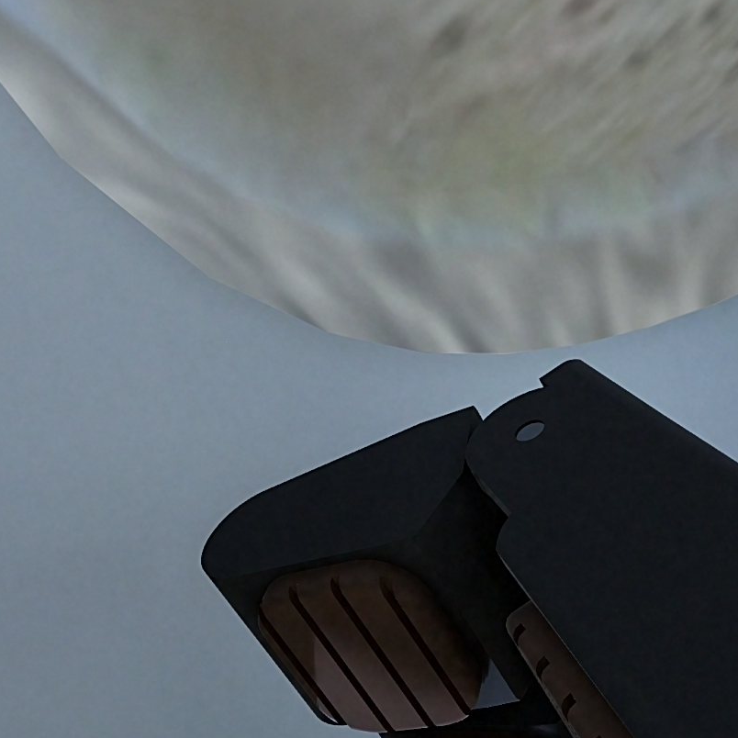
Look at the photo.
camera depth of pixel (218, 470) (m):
0.103
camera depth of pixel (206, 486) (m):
0.099
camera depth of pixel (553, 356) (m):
0.182
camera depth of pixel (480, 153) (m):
0.170
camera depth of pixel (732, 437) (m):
0.200
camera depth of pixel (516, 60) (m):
0.154
